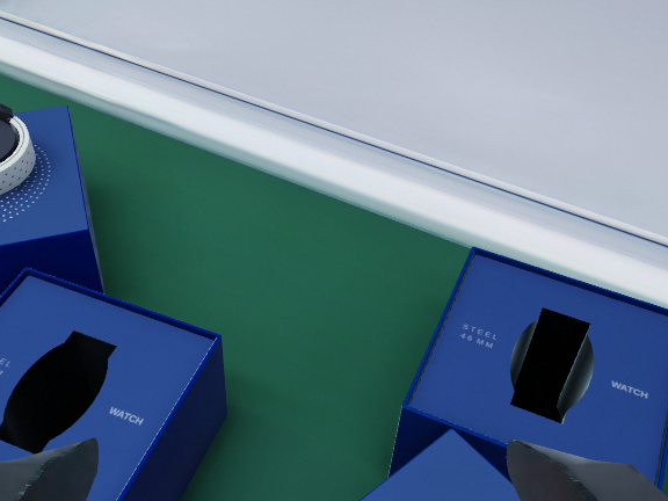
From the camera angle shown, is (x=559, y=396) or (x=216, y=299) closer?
(x=559, y=396)

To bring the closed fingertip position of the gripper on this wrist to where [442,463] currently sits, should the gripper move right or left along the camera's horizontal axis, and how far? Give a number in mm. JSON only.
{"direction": "right", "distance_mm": 56}

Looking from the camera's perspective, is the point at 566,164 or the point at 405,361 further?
the point at 566,164

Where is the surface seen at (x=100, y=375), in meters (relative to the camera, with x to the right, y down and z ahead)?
(-0.128, 0.068, 0.449)

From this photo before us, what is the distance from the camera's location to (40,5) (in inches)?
30.81

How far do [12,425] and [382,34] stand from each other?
20.09 inches

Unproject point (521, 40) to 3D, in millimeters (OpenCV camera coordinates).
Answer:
(173, -195, 775)

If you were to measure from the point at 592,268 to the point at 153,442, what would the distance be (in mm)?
326

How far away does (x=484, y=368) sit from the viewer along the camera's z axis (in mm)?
424

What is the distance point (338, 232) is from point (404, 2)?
1.074 feet

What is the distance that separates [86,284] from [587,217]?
0.351 metres

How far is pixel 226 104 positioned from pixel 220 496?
0.344 meters

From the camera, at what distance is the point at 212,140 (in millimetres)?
645

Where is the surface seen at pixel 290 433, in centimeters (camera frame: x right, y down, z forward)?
(-2.5, 10.5, 47.4)

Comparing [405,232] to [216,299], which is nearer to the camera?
[216,299]

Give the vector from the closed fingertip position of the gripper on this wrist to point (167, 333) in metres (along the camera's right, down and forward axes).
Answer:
(-0.080, 0.000, 0.245)

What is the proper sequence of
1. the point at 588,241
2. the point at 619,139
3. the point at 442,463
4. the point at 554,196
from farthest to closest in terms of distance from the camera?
the point at 619,139
the point at 554,196
the point at 588,241
the point at 442,463

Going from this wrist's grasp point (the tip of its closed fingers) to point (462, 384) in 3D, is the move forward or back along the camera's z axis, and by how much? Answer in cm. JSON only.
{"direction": "forward", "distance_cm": 23.3}

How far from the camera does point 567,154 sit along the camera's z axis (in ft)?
2.166

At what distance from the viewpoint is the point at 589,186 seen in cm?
63.5

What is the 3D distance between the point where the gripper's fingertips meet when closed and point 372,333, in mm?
345

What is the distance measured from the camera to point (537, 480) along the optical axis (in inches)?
6.17

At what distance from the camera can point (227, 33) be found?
76.2cm

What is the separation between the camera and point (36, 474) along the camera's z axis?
0.136m

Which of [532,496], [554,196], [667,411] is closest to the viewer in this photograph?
[532,496]

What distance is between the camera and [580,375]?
0.454m

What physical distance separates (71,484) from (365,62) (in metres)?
0.626
